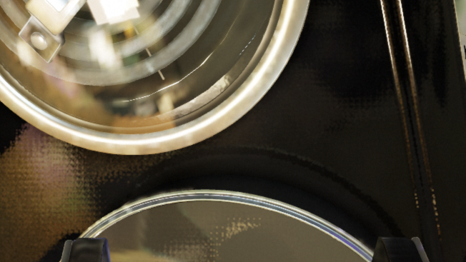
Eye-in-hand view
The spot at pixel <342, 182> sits 0.168 m from the gripper's fingertips.
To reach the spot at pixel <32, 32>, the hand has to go left.
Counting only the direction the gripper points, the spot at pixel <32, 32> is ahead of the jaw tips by 0.150 m.
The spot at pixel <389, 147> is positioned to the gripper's right.
